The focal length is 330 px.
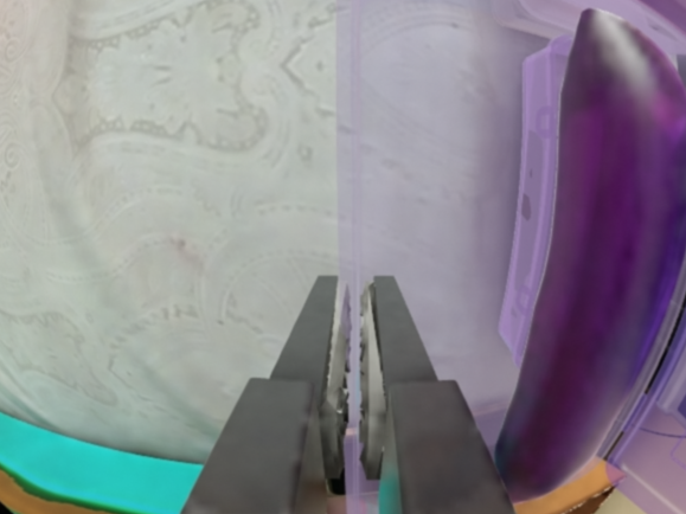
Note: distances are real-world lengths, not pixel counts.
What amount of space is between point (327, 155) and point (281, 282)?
0.196 ft

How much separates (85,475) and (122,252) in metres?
0.176

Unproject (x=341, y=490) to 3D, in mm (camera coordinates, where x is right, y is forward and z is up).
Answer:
(-2, 188, -164)

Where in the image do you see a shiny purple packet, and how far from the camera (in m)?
(572, 403), 0.063 m

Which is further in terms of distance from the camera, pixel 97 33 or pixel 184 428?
pixel 184 428

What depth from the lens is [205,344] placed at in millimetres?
153

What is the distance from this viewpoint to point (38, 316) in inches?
5.59

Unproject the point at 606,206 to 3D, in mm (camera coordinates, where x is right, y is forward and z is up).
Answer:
(55, 52, 11)

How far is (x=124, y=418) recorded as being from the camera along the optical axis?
17.0 cm

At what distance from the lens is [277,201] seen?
134 millimetres

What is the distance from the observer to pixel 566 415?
64 mm

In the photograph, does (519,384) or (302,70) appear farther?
(302,70)

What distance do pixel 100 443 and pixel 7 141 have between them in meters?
0.225

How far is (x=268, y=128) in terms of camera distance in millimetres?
123

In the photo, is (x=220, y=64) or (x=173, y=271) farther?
(x=173, y=271)

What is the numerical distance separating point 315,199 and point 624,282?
0.114 metres

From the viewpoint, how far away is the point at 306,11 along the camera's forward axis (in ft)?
0.350

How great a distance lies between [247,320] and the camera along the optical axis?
0.151 meters
